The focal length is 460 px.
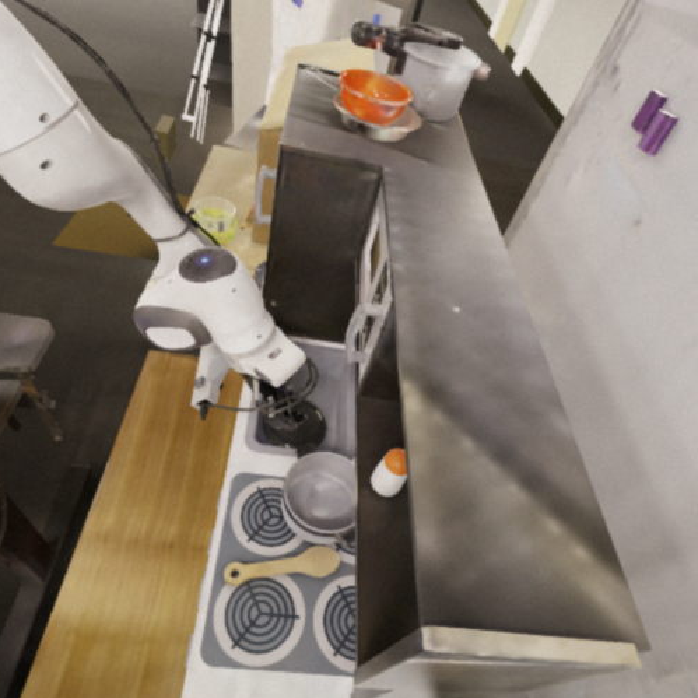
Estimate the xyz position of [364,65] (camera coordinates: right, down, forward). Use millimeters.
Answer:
(39, -786, 1349)

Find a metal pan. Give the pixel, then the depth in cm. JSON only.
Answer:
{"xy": [392, 129], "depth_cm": 69.0}

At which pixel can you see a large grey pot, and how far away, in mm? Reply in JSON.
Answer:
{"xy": [438, 101], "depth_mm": 780}

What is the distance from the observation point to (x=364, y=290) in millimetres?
680

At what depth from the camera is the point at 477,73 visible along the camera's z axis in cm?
79.1

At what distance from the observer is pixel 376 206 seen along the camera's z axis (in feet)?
2.27

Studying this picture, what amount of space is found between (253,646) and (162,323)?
42.4cm

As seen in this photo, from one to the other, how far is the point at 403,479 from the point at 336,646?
0.27 meters

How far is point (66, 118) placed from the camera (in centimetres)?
44.2

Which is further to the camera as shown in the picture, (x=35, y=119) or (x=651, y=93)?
(x=651, y=93)

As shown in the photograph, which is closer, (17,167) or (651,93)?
(17,167)

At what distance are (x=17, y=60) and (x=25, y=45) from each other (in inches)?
0.79

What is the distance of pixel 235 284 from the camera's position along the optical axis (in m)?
0.57

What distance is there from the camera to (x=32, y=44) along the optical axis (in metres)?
0.42

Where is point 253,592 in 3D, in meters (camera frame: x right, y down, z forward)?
(-0.127, 0.323, 0.586)

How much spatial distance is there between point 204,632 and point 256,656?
0.07 meters

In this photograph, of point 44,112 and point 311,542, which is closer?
point 44,112

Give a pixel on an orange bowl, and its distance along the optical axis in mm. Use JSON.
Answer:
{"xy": [374, 94], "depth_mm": 758}

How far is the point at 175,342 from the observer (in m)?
0.62

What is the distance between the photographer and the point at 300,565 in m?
0.61
